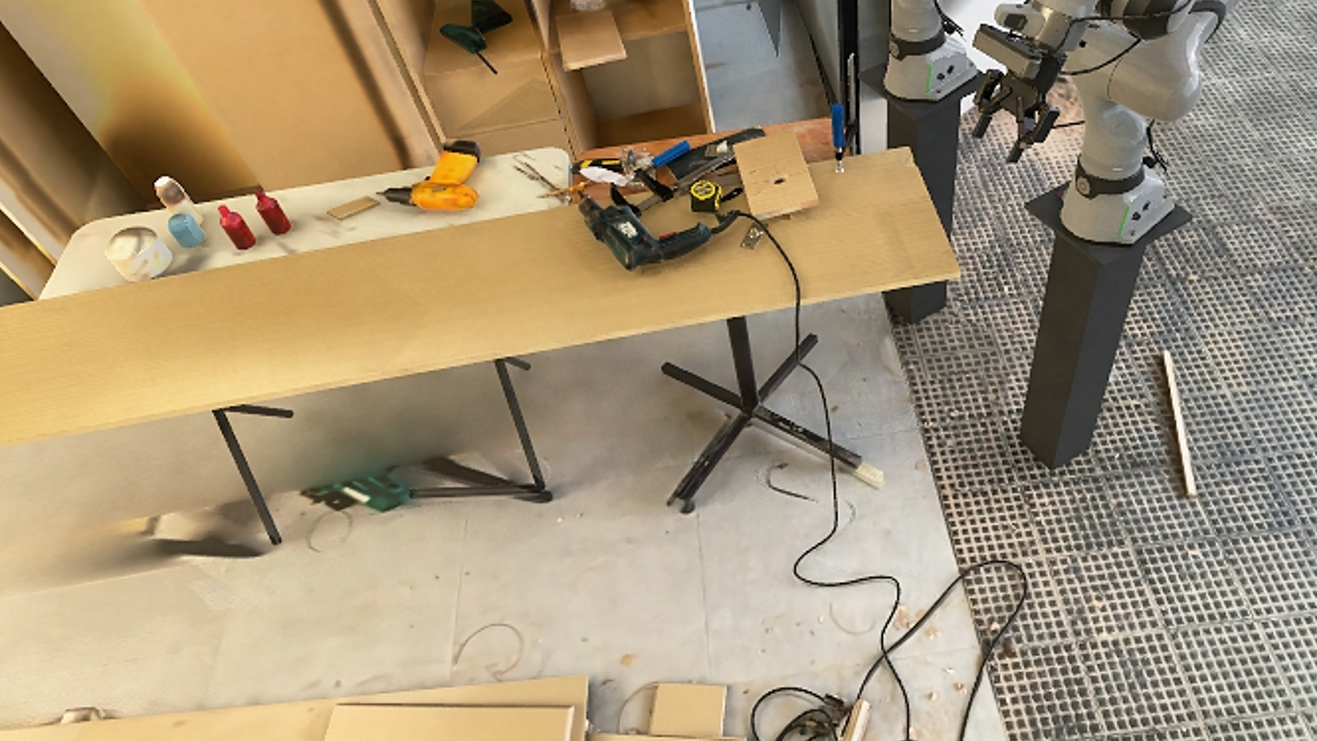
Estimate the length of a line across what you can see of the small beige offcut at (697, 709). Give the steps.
Physical size ≈ 16.0 cm
Opposite edges: (655, 707), (724, 711)
Size in pixels = √((724 − 655)² + (711 − 707)²) = 69 px
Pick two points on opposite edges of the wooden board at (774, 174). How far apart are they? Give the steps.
Physical size ≈ 14.2 cm
Opposite edges: (743, 184), (805, 166)
Size in pixels = √((805 − 743)² + (184 − 166)²) = 65 px
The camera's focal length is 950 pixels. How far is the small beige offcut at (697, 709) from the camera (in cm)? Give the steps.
Depth = focal length × physical size / size in pixels = 950 × 16.0 / 69 = 220.3 cm
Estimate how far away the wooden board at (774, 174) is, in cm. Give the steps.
Depth = focal length × physical size / size in pixels = 950 × 14.2 / 65 = 207.5 cm
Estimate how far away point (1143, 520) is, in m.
2.397
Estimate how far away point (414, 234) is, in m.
2.119
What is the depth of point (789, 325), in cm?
292.0
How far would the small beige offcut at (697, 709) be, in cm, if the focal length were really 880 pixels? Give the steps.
Depth = focal length × physical size / size in pixels = 880 × 16.0 / 69 = 204.1 cm
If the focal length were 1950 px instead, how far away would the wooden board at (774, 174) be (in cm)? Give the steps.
Depth = focal length × physical size / size in pixels = 1950 × 14.2 / 65 = 426.0 cm
